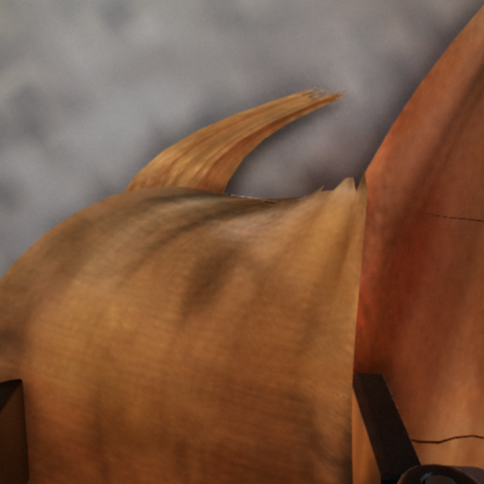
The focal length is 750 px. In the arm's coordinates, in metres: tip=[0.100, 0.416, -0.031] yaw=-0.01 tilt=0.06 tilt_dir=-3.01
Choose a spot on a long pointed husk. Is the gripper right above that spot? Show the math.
Long pointed husk: pixel (207, 160)
Spot straight below the gripper: (204, 355)
Gap right in the picture: about 0.002 m
Gap up in the picture: about 0.048 m
Picture right, in the arm's axes = (cos(yaw), sin(yaw)) = (cos(-0.01), sin(-0.01)) = (1.000, -0.010)
Picture up, in the arm's axes = (-sin(yaw), cos(yaw)) = (0.010, 1.000)
Move = gap right * picture right + gap up * picture up = 0.002 * (1.000, -0.010) + 0.048 * (0.010, 1.000) = (0.002, 0.048) m
Target = tip + move = (0.100, 0.416) + (0.002, 0.048) = (0.102, 0.464) m
Distance to move = sqrt(0.002^2 + 0.048^2) = 0.048 m
Lined up (within 0.02 m)? 0.048 >= 0.02, so no
